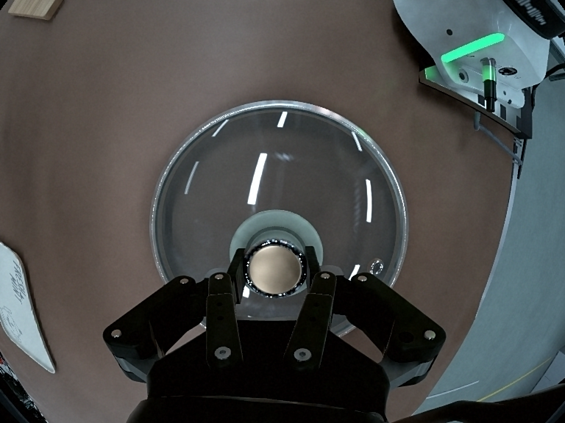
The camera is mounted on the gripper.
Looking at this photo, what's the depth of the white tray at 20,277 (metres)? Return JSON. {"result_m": 0.224}
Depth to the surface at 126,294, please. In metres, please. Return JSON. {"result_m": 0.237}
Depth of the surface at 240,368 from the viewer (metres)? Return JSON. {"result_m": 0.065}
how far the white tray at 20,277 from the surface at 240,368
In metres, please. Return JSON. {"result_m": 0.480}
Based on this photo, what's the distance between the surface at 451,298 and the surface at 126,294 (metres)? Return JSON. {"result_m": 0.425}
